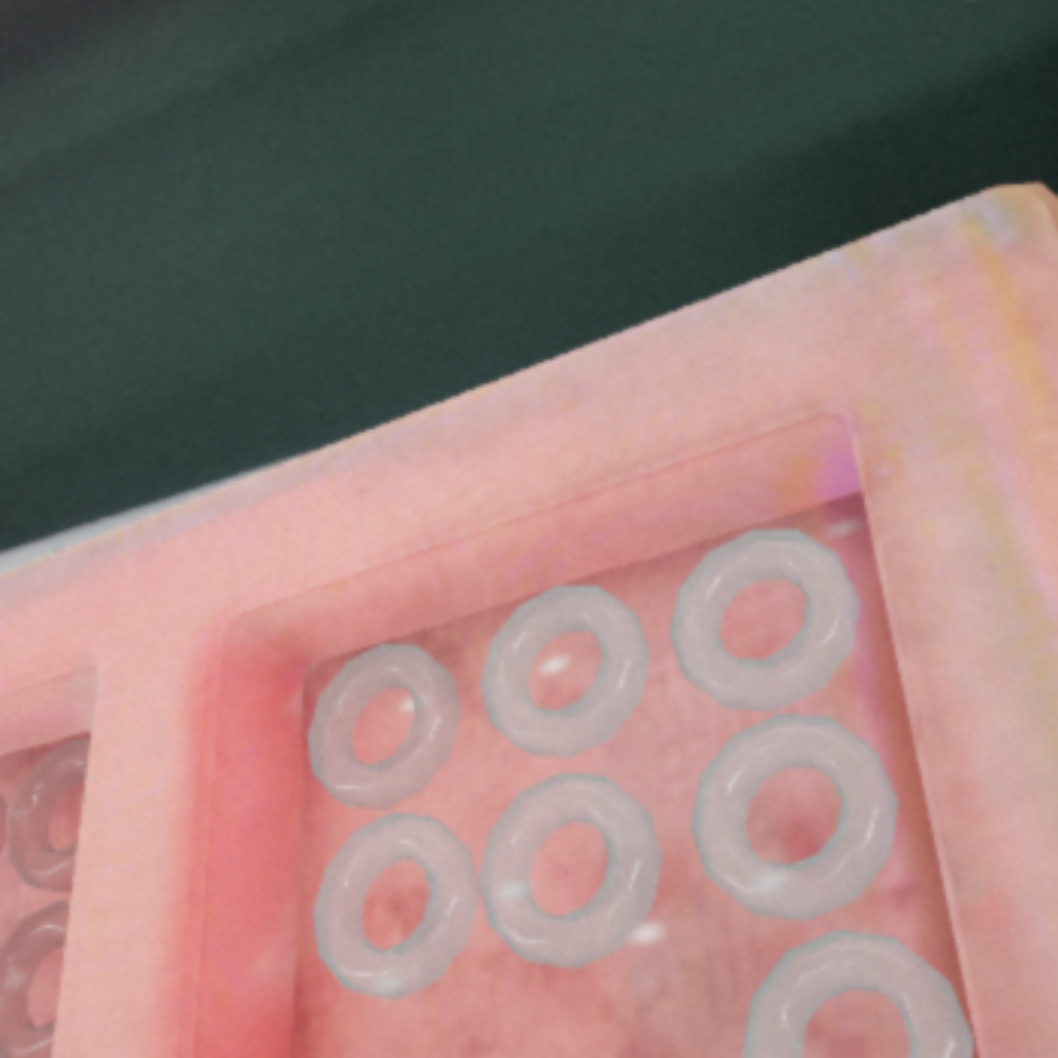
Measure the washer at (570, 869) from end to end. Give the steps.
Physical size ~ 1.6 cm
Opposite edges: (510, 945), (630, 795)
Size in pixels = sqrt((630 - 510)**2 + (945 - 795)**2) = 192 px
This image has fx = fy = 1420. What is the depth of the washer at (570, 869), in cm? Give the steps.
Distance from the camera = focal length * physical size / size in pixels = 1420 * 1.6 / 192 = 11.8 cm
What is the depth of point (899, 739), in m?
0.116
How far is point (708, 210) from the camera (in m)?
0.199
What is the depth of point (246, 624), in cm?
14.4
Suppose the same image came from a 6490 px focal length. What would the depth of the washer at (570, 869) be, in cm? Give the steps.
Distance from the camera = focal length * physical size / size in pixels = 6490 * 1.6 / 192 = 54.1 cm
